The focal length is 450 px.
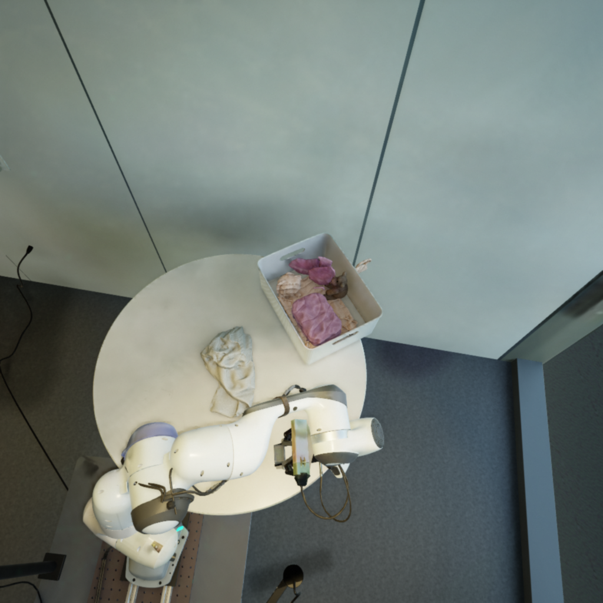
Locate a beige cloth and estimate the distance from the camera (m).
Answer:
(235, 358), 1.490 m

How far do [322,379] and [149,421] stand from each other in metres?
0.573

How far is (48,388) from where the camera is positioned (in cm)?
255.4

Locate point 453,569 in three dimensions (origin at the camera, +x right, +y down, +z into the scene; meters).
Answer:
(0.753, 1.328, 2.218)

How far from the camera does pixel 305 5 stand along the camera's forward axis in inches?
43.60

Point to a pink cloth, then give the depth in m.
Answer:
(326, 327), 1.508 m

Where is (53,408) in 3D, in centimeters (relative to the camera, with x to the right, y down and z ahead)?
(-138.7, 60.2, 250.3)

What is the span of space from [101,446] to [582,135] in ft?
8.344

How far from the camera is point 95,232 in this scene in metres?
2.218

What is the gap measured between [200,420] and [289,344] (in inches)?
15.22

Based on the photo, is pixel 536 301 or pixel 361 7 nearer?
pixel 361 7

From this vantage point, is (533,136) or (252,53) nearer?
(252,53)

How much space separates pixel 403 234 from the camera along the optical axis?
1830 mm

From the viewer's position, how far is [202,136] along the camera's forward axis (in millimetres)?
1541

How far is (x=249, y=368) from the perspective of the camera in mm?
1500

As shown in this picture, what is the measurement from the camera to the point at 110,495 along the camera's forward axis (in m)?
0.900

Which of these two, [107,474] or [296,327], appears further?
[296,327]

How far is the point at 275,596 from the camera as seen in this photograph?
102.4 centimetres

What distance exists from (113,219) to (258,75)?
1125mm
